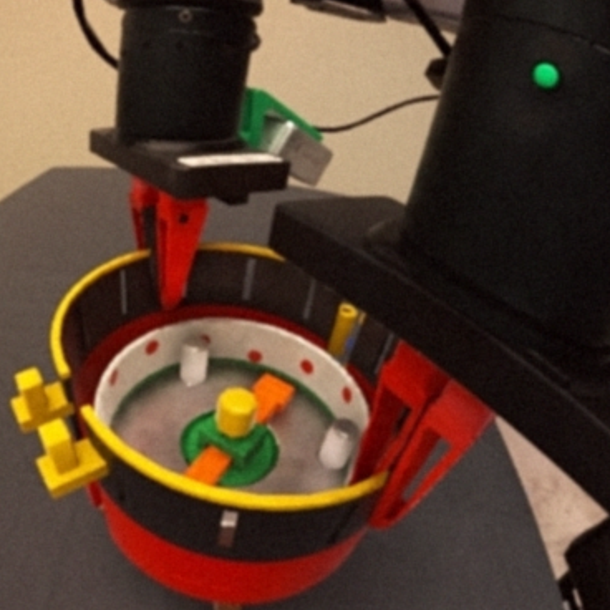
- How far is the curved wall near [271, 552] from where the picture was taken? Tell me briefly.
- 11.8 cm from the camera.
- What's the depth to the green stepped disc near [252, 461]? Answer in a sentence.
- I'd estimate 19.7 cm.
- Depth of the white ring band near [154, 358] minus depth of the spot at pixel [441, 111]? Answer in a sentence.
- The white ring band near [154, 358] is farther by 14.8 cm.
